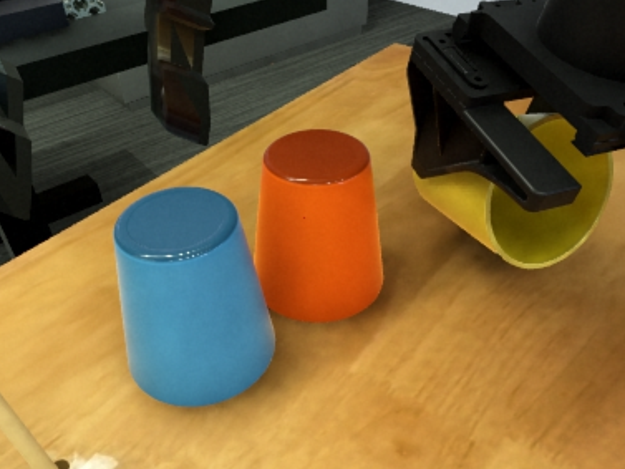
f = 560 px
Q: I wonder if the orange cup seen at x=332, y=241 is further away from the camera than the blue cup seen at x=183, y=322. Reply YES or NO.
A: YES
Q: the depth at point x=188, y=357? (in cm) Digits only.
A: 24.6
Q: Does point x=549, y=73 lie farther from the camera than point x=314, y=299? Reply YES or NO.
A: NO
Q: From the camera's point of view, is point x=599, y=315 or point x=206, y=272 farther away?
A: point x=599, y=315
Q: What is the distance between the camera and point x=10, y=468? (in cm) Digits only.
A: 24.0
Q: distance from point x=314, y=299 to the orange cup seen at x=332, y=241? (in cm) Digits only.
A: 3.7
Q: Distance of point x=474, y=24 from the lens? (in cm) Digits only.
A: 24.4
